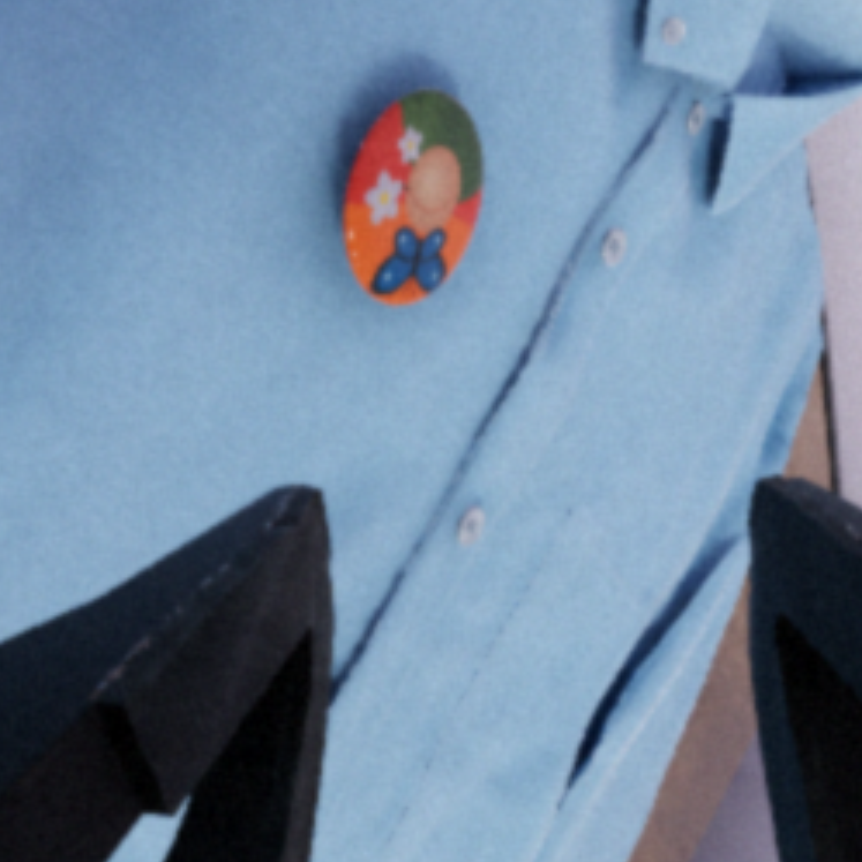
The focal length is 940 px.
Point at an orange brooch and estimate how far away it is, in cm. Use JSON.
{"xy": [420, 157], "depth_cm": 17.5}
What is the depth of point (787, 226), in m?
0.396
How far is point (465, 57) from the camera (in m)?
0.195
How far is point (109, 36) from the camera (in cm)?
12.3
